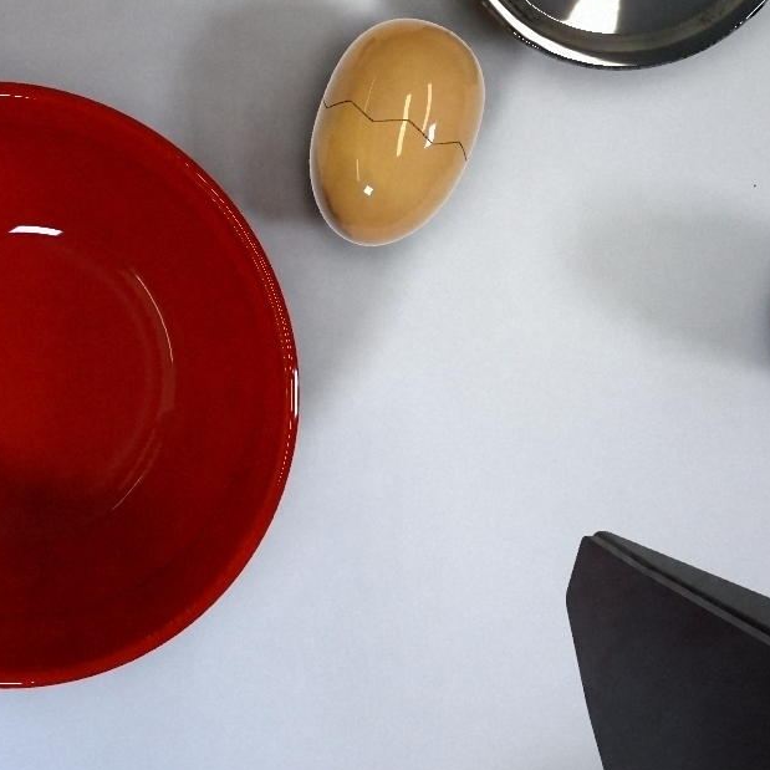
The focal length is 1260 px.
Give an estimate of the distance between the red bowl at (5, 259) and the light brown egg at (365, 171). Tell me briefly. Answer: Just about 11.8 centimeters.
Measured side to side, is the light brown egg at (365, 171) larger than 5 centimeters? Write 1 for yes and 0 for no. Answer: 0
